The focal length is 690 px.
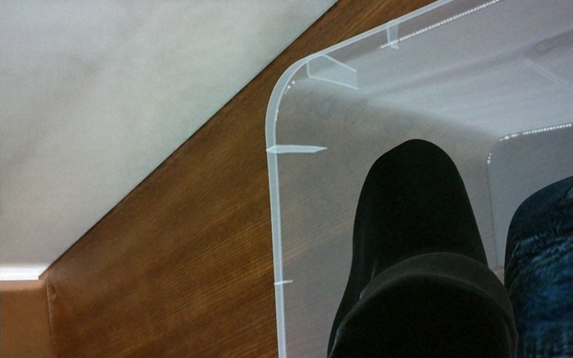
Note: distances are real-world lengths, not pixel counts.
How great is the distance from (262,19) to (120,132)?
0.542ft

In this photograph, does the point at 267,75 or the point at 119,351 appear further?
the point at 119,351

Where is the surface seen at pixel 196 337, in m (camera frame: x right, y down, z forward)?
(-0.073, 0.128, 0.561)

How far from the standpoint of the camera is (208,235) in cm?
55.7

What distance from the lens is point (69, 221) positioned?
27.42 inches

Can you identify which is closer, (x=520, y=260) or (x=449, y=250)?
(x=449, y=250)

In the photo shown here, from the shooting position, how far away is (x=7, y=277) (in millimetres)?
806

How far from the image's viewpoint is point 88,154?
0.577 m

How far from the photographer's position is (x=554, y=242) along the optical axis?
0.237m

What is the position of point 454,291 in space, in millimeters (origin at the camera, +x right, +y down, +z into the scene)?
(24, 16, 99)

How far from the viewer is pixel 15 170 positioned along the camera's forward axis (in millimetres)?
574

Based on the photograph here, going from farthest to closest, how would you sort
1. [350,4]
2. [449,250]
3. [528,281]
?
1. [350,4]
2. [528,281]
3. [449,250]

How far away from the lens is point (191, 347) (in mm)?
565

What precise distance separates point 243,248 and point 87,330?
0.923ft

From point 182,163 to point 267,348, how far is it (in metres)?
0.187

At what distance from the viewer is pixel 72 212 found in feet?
2.225

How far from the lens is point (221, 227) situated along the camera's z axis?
0.544 meters

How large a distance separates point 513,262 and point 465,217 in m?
0.081

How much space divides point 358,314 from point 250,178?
1.396ft

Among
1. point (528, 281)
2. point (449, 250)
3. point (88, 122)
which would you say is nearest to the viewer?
point (449, 250)

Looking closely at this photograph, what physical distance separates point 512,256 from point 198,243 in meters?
0.345

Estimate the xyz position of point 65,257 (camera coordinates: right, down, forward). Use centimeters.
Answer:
(-24.7, 8.7, 77.1)

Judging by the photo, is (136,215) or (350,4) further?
(136,215)
